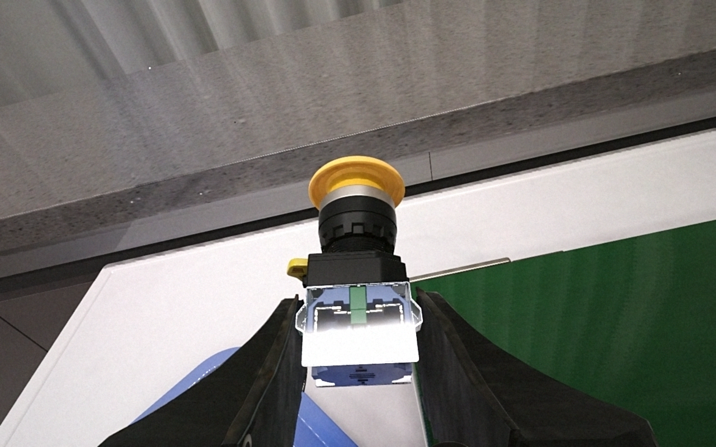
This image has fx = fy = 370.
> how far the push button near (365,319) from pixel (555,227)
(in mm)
292
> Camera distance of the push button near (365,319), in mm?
103
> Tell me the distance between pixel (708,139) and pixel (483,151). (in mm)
225
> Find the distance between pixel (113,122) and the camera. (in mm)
559
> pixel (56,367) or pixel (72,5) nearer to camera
pixel (56,367)
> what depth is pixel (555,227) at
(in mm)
333
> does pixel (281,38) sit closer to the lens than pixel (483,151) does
no
